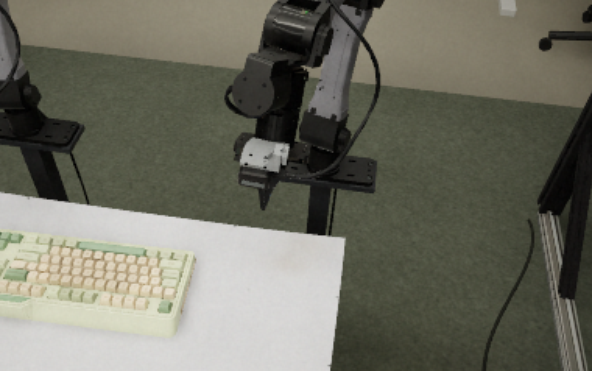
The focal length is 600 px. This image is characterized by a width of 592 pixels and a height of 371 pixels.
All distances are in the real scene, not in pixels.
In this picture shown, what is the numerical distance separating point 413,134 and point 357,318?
0.862 m

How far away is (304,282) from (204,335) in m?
0.189

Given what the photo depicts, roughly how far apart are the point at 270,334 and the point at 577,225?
1.220 m

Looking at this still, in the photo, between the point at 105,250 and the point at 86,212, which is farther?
the point at 86,212

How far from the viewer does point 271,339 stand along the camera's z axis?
3.086 ft

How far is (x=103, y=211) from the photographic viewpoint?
1.106m

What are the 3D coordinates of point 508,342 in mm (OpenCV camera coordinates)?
(607, 448, 1736)

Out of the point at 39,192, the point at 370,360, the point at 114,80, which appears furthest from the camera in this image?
the point at 114,80

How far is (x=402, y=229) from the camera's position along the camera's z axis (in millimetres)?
2005

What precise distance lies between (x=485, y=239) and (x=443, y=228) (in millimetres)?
137

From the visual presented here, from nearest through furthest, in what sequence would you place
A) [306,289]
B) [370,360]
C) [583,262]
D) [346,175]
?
1. [306,289]
2. [346,175]
3. [370,360]
4. [583,262]

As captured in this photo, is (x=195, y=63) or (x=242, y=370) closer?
(x=242, y=370)

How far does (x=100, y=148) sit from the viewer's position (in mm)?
2211

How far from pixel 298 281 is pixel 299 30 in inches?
17.35

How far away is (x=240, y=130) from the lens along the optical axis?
7.591 feet

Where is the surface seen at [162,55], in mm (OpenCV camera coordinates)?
(-590, -576, 2640)

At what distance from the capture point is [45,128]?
1.227m

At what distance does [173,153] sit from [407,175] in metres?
0.859

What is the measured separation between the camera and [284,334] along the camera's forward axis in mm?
947

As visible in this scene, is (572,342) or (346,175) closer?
(346,175)

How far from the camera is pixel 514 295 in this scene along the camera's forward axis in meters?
1.847

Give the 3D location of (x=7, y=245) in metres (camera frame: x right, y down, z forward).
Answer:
(-0.498, 0.103, 1.013)

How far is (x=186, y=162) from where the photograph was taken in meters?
2.179
